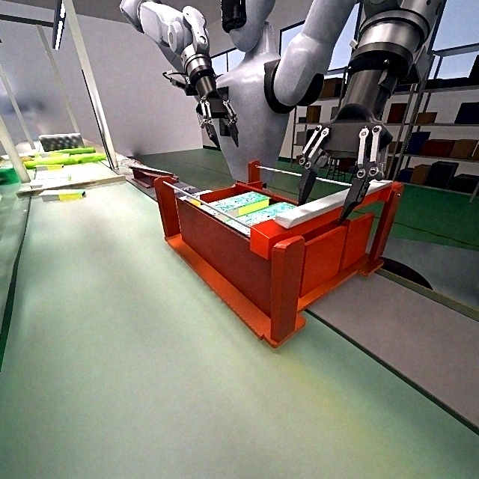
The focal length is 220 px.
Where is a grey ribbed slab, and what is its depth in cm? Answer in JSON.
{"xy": [153, 171], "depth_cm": 112.2}
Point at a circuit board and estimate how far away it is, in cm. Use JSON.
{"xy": [53, 196], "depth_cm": 98.6}
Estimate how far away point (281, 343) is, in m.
0.33
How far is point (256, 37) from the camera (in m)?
0.67
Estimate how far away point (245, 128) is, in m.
0.70
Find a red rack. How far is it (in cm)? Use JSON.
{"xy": [284, 264], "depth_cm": 25.3}
